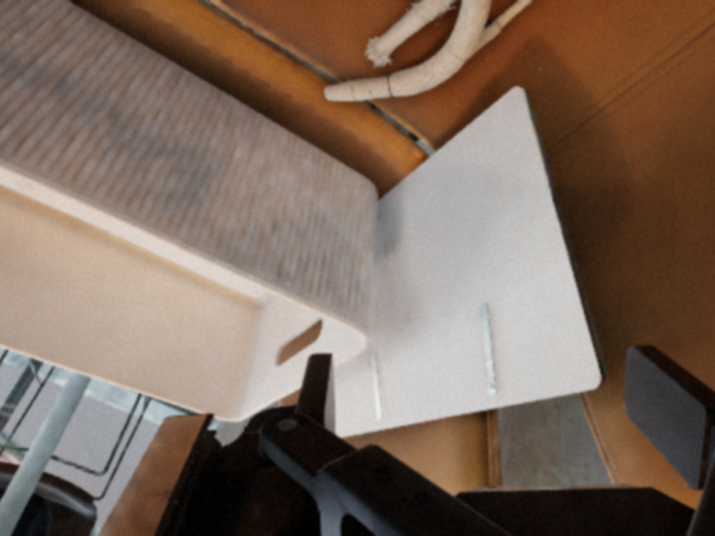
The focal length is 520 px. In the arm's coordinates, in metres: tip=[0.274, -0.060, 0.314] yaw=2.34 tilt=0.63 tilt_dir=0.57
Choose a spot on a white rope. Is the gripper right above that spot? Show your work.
White rope: at (388, 40)
Where the gripper would land: (472, 12)
Offset right in the image ≈ -0.055 m
Offset up in the image ≈ -0.027 m
Image right, in the arm's axes = (cos(yaw), sin(yaw)) = (cos(2.34), sin(2.34)) = (-0.696, 0.718)
Image up, in the arm's axes = (-sin(yaw), cos(yaw)) = (-0.718, -0.696)
Move = offset right · image right + offset up · image up = -0.055 · (-0.696, 0.718) + (-0.027) · (-0.718, -0.696) = (0.058, -0.021) m
Goal = tip + move = (0.274, -0.060) + (0.058, -0.021) = (0.332, -0.081) m
Distance to move = √(0.058² + (-0.021)²) = 0.062 m
Lined up (within 0.02 m)? 0.062 ≥ 0.02, so no
